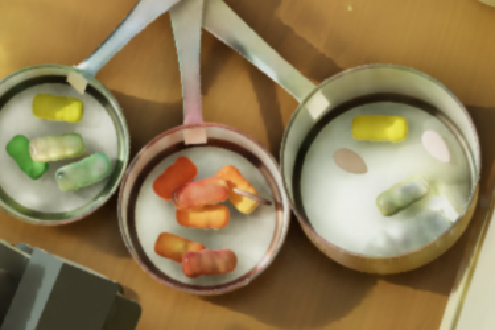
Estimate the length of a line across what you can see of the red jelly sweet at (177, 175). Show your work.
Actual size ≈ 2.0 cm
Edge pixels: (157, 193), (192, 162)
Apparent size = sqrt((192 - 157)^2 + (193 - 162)^2) = 47 px
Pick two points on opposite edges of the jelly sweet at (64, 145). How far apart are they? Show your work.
Actual size ≈ 2.4 cm
Edge pixels: (29, 152), (84, 142)
Apparent size = sqrt((84 - 29)^2 + (152 - 142)^2) = 56 px
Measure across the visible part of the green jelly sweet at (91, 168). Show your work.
Actual size ≈ 2.4 cm
Edge pixels: (58, 183), (110, 161)
Apparent size = sqrt((110 - 58)^2 + (183 - 161)^2) = 56 px
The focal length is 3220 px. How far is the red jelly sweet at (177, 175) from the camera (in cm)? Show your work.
Distance from the camera = focal length * actual size / apparent size = 3220 * 2.0 / 47 = 137.0 cm
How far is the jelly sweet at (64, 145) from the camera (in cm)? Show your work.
Distance from the camera = focal length * actual size / apparent size = 3220 * 2.4 / 56 = 138.0 cm
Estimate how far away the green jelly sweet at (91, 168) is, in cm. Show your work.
Distance from the camera = focal length * actual size / apparent size = 3220 * 2.4 / 56 = 138.0 cm
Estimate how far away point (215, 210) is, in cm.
136.6
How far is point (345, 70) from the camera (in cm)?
134.1
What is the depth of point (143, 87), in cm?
138.3
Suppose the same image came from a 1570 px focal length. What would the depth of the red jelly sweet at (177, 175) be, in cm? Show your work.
Distance from the camera = focal length * actual size / apparent size = 1570 * 2.0 / 47 = 66.8 cm
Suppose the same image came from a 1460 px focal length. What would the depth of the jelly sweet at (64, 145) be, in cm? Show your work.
Distance from the camera = focal length * actual size / apparent size = 1460 * 2.4 / 56 = 62.6 cm
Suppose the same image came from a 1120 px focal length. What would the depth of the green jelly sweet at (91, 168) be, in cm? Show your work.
Distance from the camera = focal length * actual size / apparent size = 1120 * 2.4 / 56 = 48.0 cm
